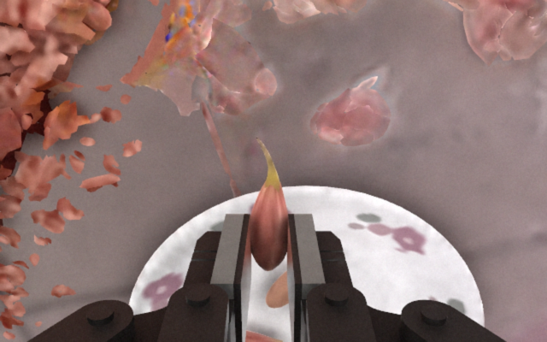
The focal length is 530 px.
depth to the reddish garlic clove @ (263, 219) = 14.2cm.
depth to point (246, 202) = 20.3cm.
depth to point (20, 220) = 23.5cm.
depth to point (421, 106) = 21.2cm.
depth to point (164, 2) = 19.8cm.
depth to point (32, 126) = 21.6cm.
